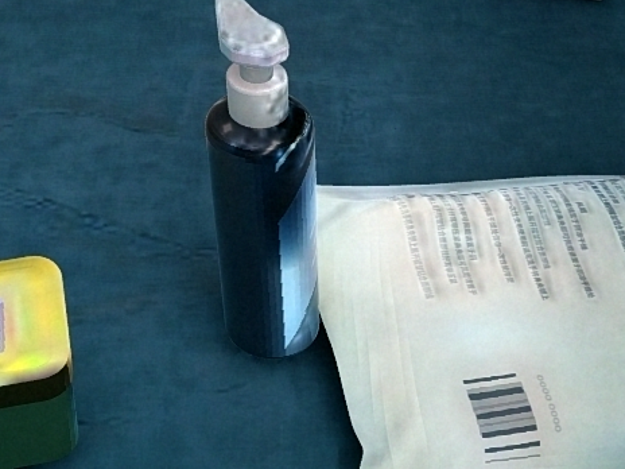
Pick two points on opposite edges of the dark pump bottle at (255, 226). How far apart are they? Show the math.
Physical span: about 4.4 cm
Endpoints: (215, 228), (316, 225)
Span in pixels = sqrt((316 - 215)^2 + (228 - 225)^2) = 101 px
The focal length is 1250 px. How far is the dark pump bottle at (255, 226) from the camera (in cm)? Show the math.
Distance = focal length * physical span / span in pixels = 1250 * 4.4 / 101 = 54.5 cm
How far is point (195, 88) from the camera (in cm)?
75.0
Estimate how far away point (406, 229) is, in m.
0.602
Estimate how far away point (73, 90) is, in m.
0.739
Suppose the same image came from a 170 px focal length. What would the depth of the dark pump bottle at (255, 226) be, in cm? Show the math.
Distance = focal length * physical span / span in pixels = 170 * 4.4 / 101 = 7.4 cm
